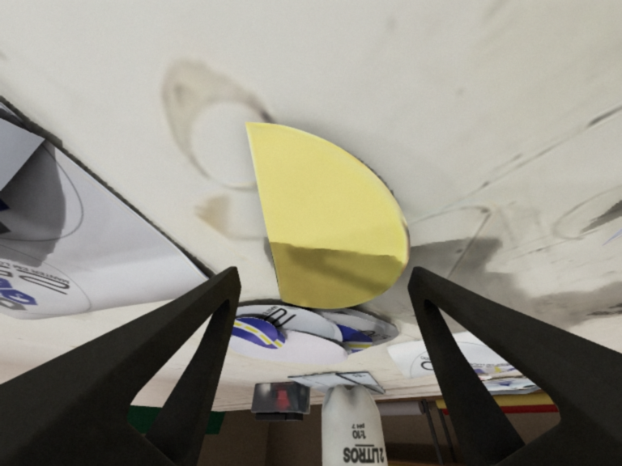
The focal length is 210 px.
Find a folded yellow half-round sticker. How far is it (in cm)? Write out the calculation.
Location: (329, 232)
Edges: (264, 220), (392, 194)
Span in pixels = √((392 − 264)² + (220 − 194)²) = 131 px
Real span ≈ 5.7 cm
Depth = focal length × real span / span in pixels = 210 × 5.7 / 131 = 9.1 cm
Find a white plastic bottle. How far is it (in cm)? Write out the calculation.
Location: (340, 437)
Edges: (321, 425), (381, 425)
Span in pixels = 381 − 321 = 60 px
Real span ≈ 11.1 cm
Depth = focal length × real span / span in pixels = 210 × 11.1 / 60 = 38.9 cm
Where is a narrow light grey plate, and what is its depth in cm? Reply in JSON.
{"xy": [330, 381], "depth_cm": 41.8}
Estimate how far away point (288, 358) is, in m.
0.263
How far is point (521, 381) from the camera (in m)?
0.405
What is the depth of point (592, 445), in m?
0.038
